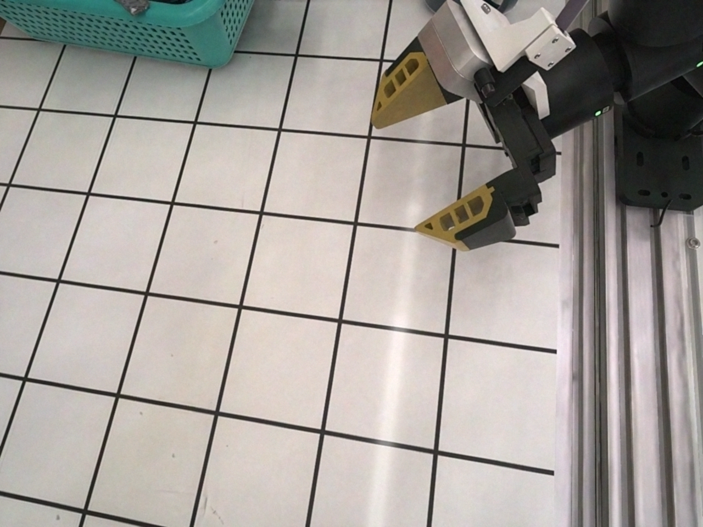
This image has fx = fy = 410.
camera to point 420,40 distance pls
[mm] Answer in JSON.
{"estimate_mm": 225}

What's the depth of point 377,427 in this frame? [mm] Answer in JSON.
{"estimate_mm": 364}

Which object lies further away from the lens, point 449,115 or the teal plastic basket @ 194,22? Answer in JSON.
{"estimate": "point 449,115"}

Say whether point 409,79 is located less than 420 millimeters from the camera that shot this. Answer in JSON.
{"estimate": true}

